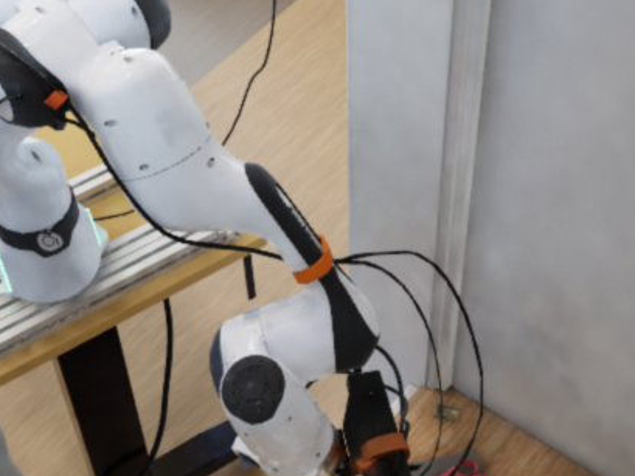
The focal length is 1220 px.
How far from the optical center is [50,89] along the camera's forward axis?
1.174 meters

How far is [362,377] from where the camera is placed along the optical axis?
4.605ft

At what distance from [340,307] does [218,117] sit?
1867 mm

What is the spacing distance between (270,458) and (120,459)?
909mm

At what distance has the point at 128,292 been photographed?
182.6cm

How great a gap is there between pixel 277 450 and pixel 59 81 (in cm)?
43.3

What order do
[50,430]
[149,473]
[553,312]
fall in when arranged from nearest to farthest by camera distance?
[553,312] → [149,473] → [50,430]

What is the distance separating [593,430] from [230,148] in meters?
1.651

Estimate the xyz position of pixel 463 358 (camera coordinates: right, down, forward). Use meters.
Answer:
(0.192, 0.160, 1.624)

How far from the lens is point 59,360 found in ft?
5.979

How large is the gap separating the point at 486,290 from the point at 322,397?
3.632ft

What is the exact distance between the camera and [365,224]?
4.986ft

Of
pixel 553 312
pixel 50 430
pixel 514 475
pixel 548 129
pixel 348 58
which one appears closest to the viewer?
pixel 548 129

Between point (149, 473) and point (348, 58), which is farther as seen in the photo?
point (149, 473)

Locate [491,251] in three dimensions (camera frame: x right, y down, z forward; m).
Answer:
(0.202, 0.016, 1.431)

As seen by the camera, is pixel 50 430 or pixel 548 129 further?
pixel 50 430

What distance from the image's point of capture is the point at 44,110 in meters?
1.192

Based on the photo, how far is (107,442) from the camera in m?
2.055

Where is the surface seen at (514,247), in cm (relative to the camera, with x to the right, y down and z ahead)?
(22.4, 1.0, 139.7)

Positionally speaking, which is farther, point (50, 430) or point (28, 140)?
point (50, 430)

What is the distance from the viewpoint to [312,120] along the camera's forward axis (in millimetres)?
3071

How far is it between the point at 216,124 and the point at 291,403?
6.269 ft

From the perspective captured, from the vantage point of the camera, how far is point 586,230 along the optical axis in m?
1.299
